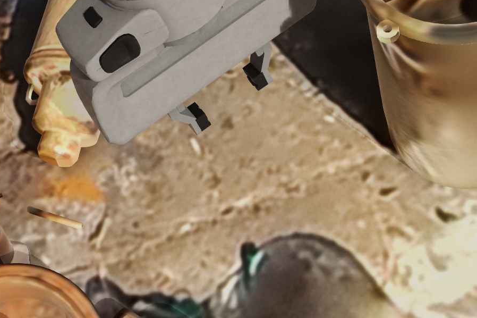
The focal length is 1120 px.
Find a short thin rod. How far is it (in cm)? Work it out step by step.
Position in the image: (53, 218)
Opposite edges: (29, 209), (82, 226)
Span in the image = sqrt((82 - 29)**2 + (226 - 209)**2) = 56 px
Real span ~ 4.9 cm
Depth = focal length * real span / span in the image = 1120 * 4.9 / 56 = 98.0 cm
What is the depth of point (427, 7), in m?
0.776
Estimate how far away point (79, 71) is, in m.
0.830
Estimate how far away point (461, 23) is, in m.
0.763
